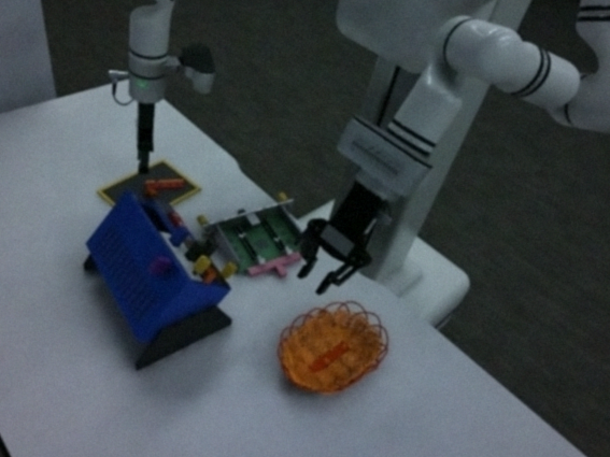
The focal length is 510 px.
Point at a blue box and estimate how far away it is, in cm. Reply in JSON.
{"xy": [161, 301], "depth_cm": 65.4}
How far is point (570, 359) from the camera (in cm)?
171.0
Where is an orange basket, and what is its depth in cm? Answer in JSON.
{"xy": [320, 386], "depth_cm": 70.9}
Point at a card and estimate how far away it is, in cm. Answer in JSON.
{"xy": [266, 229], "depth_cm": 90.9}
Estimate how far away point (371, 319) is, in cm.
81.2
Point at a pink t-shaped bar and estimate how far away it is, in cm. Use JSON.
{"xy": [268, 267], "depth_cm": 84.9}
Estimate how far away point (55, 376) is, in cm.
67.5
